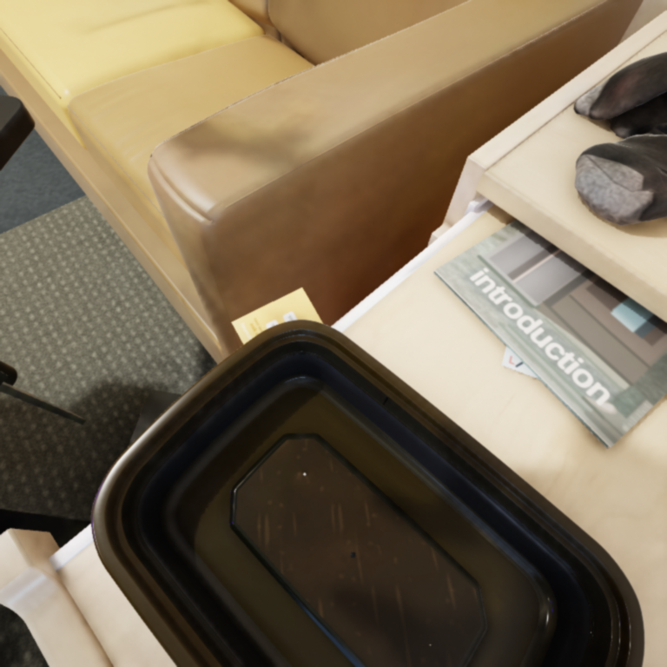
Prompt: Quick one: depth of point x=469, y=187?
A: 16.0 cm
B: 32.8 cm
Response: B: 32.8 cm

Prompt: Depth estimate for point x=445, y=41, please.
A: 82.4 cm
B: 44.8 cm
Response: B: 44.8 cm

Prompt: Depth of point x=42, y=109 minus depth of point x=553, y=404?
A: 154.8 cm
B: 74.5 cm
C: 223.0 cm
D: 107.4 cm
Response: B: 74.5 cm

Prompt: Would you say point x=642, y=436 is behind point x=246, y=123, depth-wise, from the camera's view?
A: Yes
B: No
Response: B: No

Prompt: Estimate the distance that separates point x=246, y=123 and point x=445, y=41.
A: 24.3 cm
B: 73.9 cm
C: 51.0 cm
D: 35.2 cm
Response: A: 24.3 cm

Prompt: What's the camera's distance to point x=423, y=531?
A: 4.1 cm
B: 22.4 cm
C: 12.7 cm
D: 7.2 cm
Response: B: 22.4 cm

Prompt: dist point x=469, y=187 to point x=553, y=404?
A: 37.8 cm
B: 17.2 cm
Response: B: 17.2 cm

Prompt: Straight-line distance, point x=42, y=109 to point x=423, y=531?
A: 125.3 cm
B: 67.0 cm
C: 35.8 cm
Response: A: 125.3 cm

